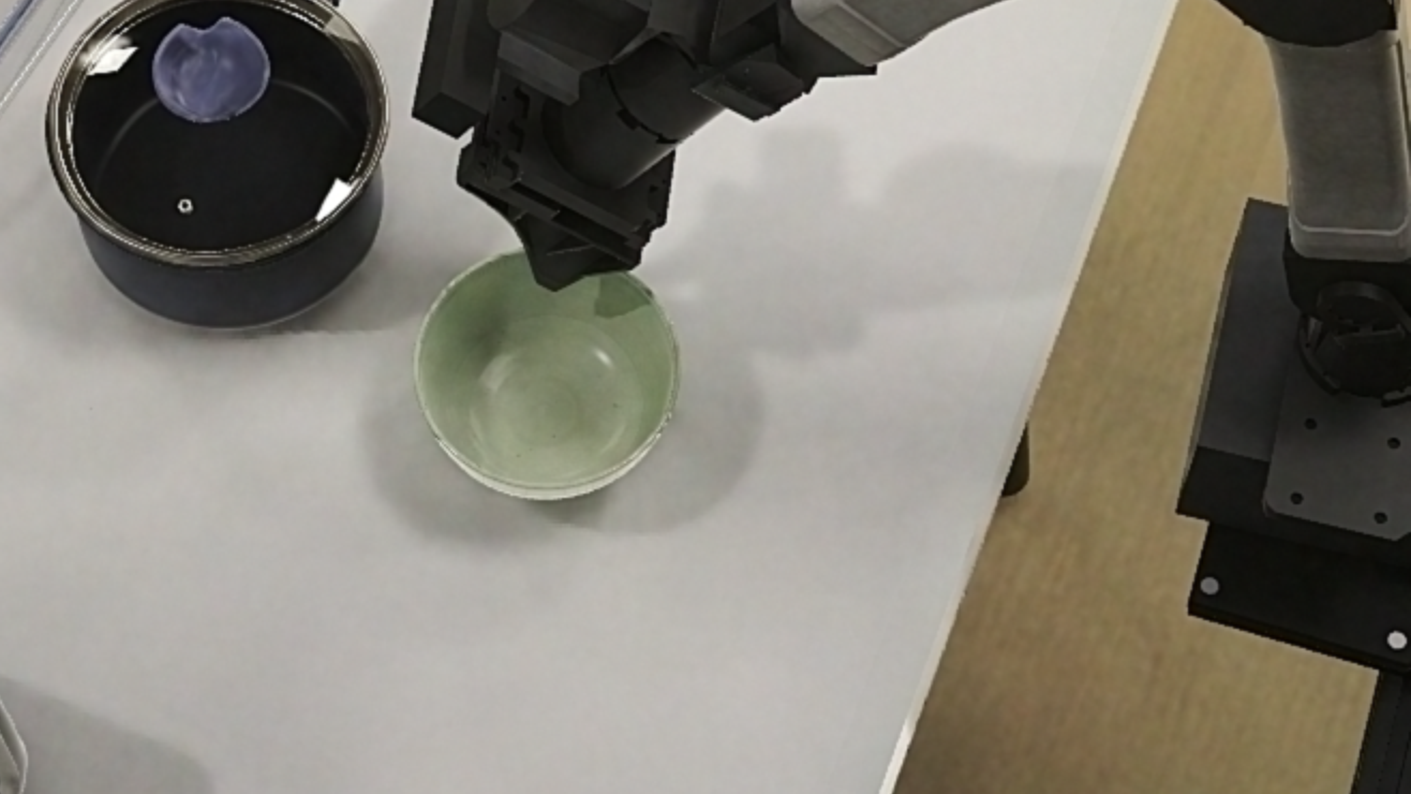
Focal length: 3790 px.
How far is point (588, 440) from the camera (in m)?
1.88
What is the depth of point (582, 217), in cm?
178.9
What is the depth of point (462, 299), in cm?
187.9
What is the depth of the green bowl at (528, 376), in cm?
185.9
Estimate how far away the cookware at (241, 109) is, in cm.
186.7
